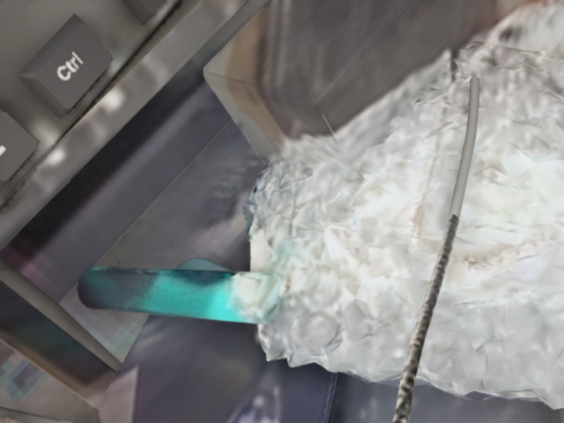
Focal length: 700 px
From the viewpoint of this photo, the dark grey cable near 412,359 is 5.5 in away.
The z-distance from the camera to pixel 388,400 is 8.9 in.
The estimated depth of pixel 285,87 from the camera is 7.9 in.
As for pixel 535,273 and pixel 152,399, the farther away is pixel 152,399.
